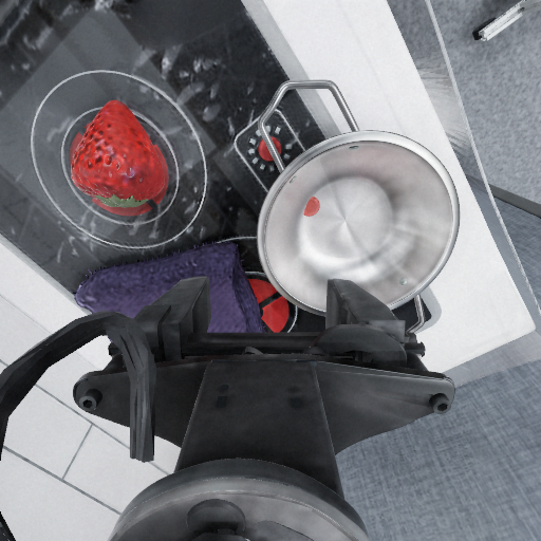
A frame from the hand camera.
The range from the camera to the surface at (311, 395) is 0.07 metres.
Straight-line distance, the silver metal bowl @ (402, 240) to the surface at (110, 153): 0.15 metres.
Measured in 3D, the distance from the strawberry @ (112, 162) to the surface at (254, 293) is 0.11 metres.
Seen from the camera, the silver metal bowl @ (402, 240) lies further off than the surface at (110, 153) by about 0.05 metres.
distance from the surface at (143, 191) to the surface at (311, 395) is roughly 0.12 metres
